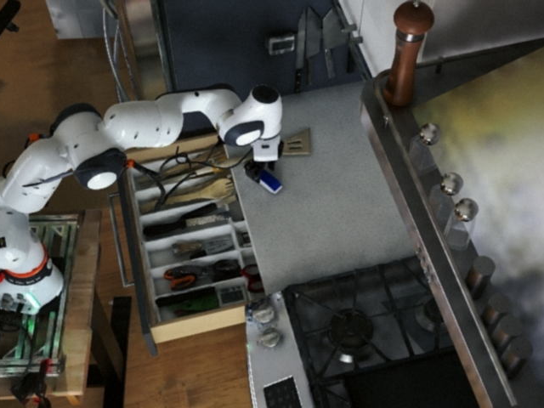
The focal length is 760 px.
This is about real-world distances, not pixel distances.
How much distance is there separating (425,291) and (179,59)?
954 millimetres

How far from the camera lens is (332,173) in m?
2.27

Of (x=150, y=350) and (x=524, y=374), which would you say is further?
(x=150, y=350)

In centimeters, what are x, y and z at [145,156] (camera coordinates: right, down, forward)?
(-40.4, -15.1, 243.7)

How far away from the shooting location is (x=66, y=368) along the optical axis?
209.2 cm

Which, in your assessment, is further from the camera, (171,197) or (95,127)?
(171,197)

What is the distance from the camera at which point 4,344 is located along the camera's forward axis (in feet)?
6.98

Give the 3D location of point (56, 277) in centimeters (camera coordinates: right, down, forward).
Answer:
(-60.8, 20.8, 214.9)

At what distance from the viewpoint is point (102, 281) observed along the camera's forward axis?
309.0cm

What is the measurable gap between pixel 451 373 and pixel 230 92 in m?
0.90

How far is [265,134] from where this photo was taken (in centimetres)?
200.9

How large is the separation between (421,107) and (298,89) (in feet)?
3.61

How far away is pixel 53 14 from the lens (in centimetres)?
368.4

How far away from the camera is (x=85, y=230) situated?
233.5 centimetres

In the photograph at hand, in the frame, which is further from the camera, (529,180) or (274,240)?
(274,240)

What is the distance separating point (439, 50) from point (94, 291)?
1326mm

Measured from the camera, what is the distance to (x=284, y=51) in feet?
7.30
